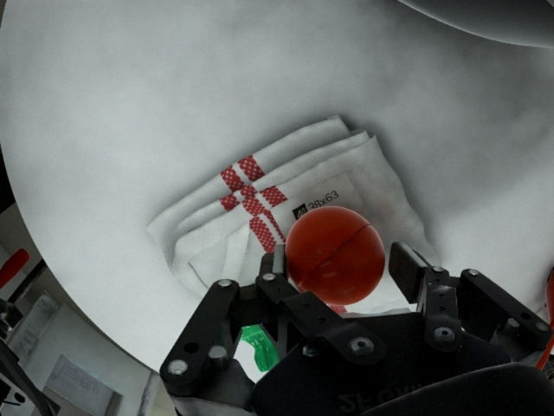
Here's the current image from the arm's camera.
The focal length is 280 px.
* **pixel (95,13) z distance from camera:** 12 centimetres
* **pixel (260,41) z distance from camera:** 13 centimetres
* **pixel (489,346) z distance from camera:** 6 centimetres
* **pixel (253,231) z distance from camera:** 18 centimetres
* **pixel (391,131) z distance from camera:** 16 centimetres
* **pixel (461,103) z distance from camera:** 14 centimetres
